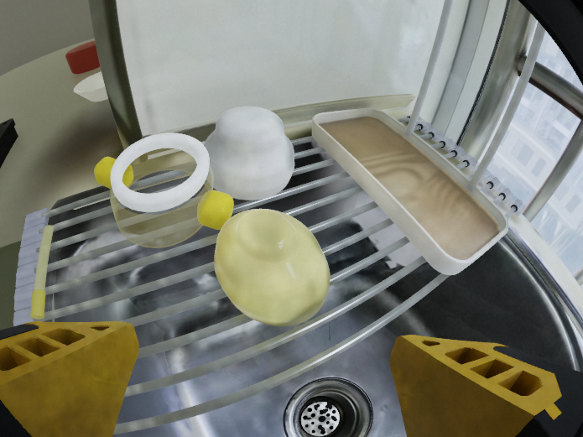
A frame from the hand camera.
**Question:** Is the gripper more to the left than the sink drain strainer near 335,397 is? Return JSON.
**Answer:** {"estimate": true}

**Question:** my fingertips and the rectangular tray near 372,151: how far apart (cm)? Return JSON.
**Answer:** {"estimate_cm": 20.5}

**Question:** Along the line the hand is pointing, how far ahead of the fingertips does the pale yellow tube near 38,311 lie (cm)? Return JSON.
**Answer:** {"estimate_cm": 2.8}

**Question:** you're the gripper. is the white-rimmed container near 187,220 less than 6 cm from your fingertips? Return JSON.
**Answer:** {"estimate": false}

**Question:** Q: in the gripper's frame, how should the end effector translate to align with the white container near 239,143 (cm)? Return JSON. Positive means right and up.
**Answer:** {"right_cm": -1.9, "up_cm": 6.4}

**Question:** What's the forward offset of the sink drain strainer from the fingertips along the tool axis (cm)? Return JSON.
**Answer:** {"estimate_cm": 14.7}

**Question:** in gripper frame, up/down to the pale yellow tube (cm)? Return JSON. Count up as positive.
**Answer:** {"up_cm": -2.7}

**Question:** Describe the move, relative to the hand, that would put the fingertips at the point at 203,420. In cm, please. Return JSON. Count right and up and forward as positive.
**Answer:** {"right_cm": -8.1, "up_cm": -23.6, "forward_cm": 9.9}

